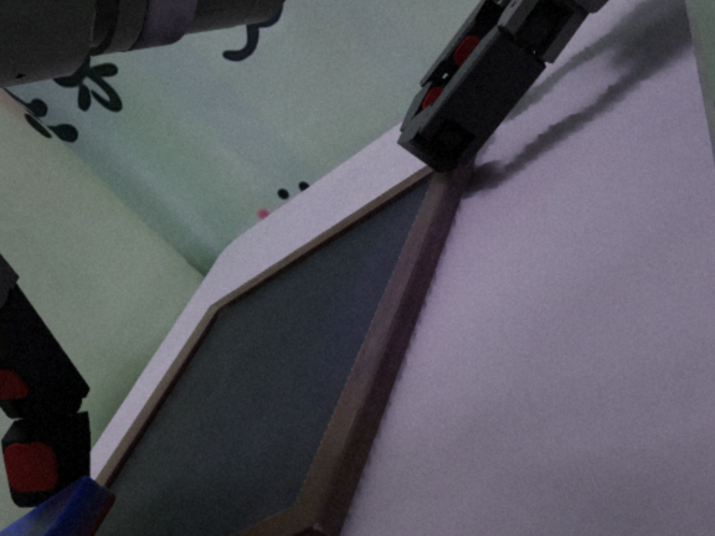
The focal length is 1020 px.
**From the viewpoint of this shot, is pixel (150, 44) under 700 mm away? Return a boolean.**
true

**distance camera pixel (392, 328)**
594 mm

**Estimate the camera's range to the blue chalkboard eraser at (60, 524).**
573 mm

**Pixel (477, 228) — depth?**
669 mm

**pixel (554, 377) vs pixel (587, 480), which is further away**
pixel (554, 377)

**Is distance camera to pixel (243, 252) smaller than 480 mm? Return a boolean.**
false

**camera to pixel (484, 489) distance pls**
423 mm

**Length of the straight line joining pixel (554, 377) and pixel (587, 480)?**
81 mm

